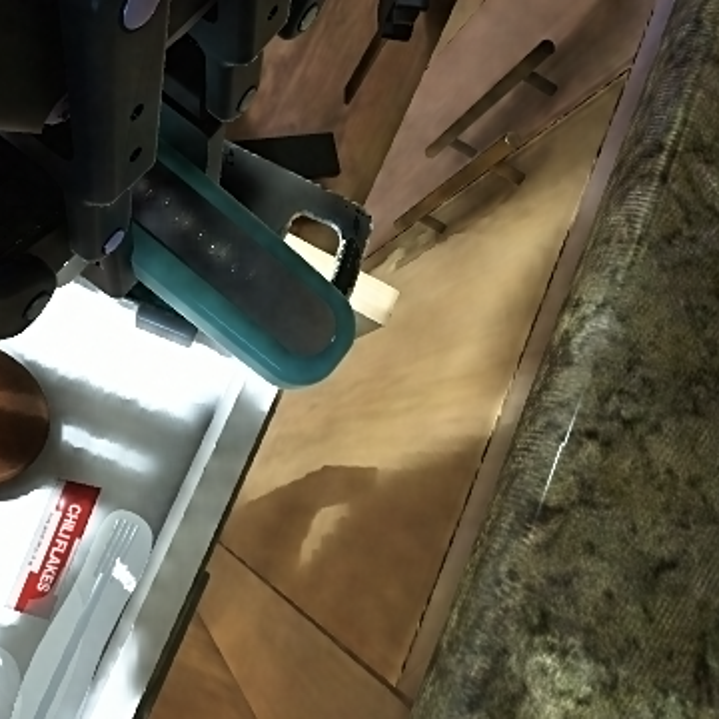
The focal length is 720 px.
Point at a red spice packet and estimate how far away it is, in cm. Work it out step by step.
Location: (50, 538)
Endpoints: (32, 598), (79, 483)
Size in pixels = √((79 - 32)² + (598 - 483)²) = 124 px
Real size ≈ 5.9 cm
Distance from the camera = focal length × real size / size in pixels = 720 × 5.9 / 124 = 34.3 cm
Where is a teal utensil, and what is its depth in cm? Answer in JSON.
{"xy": [250, 302], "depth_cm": 15.0}
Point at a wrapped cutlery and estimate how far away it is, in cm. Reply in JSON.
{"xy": [62, 676], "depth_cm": 32.9}
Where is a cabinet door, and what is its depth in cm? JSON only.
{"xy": [394, 452], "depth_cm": 52.1}
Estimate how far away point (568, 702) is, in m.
0.276
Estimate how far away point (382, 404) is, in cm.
59.4
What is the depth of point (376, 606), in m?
0.433
